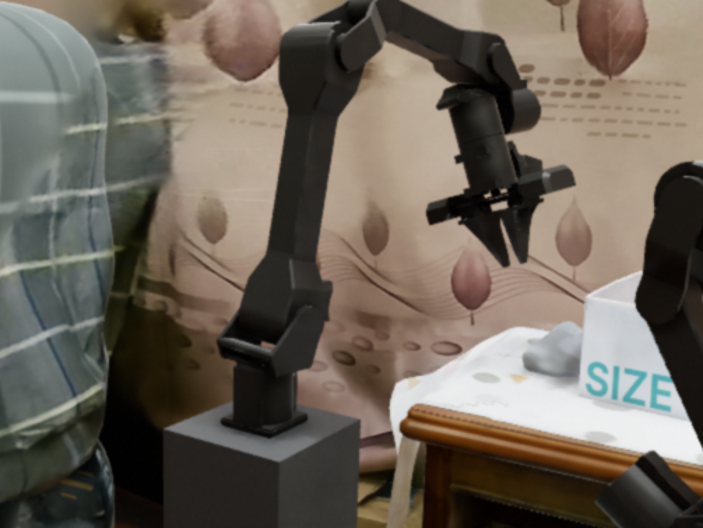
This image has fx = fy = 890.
When you look at this photo, can you tell me which of the two, the surface at [624, 207] or the white patterned cloth at [515, 391], is positioned farther away from the camera that took it?
[A] the white patterned cloth at [515, 391] [B] the surface at [624, 207]
B
The surface at [285, 247] is how far from the camera?
[A] 51 centimetres [B] 87 centimetres [C] 148 centimetres
B
How far off is the surface at [39, 409] from whoever took this picture?
[A] 135 centimetres [B] 64 centimetres
A
is the camera less than 300 centimetres away from the surface at [63, 34]
[A] No [B] Yes
B
